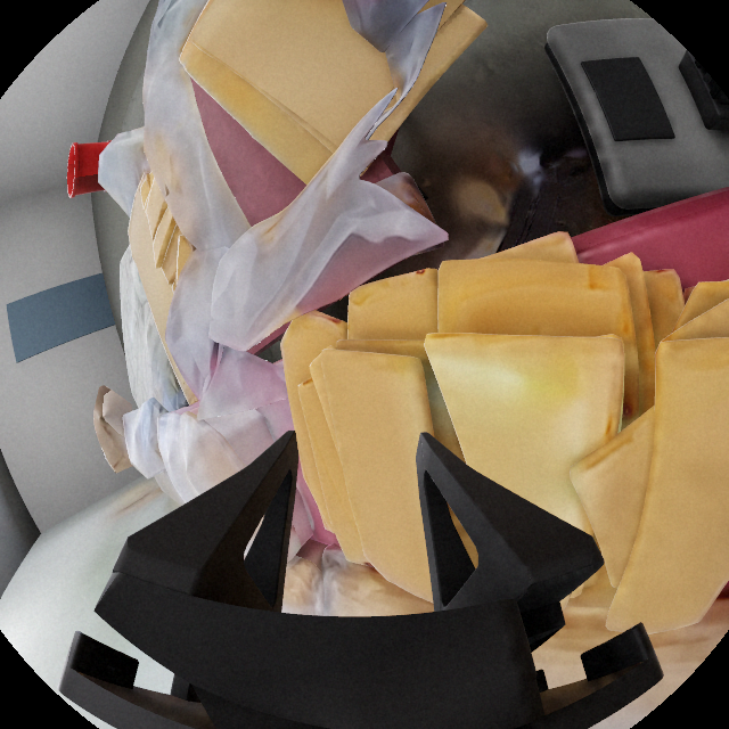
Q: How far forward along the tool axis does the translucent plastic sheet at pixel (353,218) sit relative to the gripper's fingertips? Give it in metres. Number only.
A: 0.215
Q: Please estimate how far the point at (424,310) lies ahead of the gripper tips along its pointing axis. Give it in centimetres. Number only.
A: 14.9
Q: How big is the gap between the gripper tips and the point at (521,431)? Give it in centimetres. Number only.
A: 12.3
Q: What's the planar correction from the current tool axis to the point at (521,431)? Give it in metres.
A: right by 0.105 and down by 0.042
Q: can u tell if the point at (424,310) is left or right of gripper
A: right
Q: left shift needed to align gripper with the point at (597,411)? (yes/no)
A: No
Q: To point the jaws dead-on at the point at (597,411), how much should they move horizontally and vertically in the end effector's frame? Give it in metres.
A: right by 0.142 and down by 0.013
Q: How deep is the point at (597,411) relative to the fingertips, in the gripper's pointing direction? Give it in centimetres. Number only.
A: 2.5
